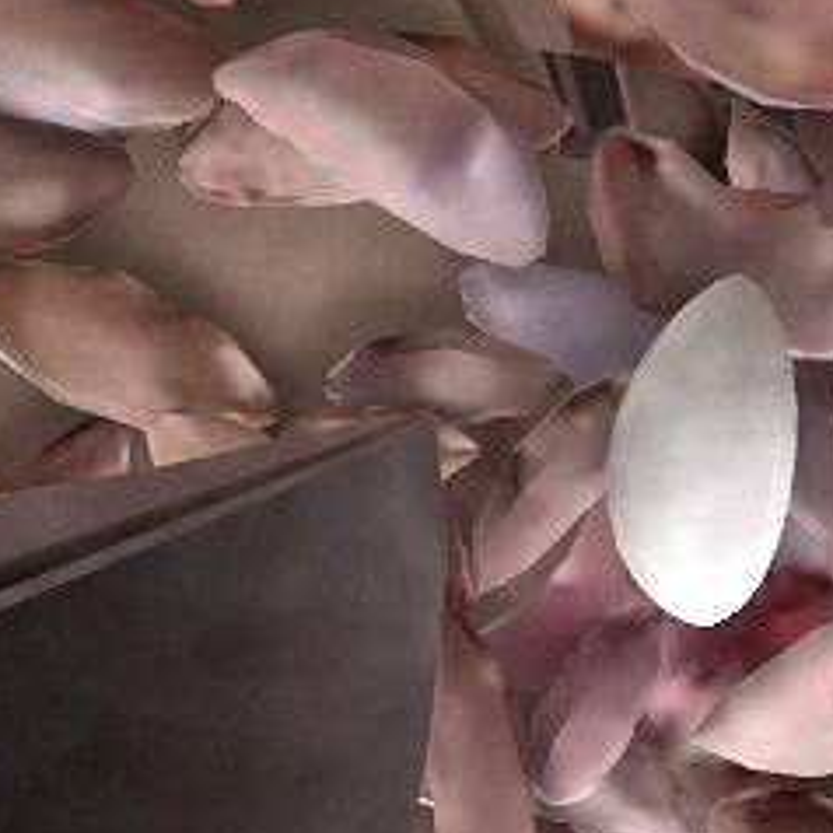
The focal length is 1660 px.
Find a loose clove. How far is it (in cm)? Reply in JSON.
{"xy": [708, 404], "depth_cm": 10.2}
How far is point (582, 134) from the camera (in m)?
0.125
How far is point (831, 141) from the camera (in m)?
0.123
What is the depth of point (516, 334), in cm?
11.6
